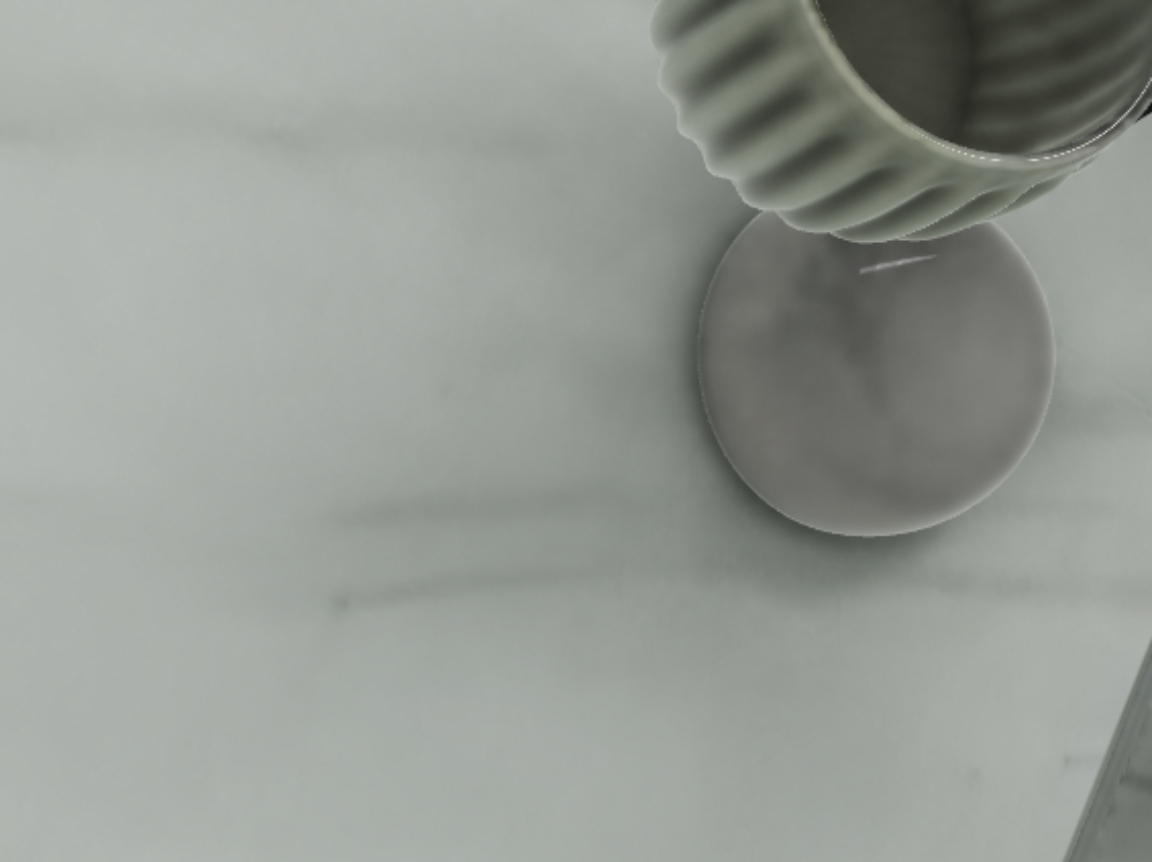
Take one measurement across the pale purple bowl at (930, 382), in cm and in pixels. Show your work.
Physical size ≈ 10.6 cm
Edges: (697, 367), (1053, 384)
Size in pixels = √((1053 - 697)² + (384 - 367)²) = 356 px
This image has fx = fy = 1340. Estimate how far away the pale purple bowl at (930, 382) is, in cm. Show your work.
Distance = focal length × physical size / size in pixels = 1340 × 10.6 / 356 = 39.9 cm
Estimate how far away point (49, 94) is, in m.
0.34
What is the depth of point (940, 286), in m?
0.38
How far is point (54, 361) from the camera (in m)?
0.34
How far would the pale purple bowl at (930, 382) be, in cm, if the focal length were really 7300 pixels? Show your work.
Distance = focal length × physical size / size in pixels = 7300 × 10.6 / 356 = 217.4 cm
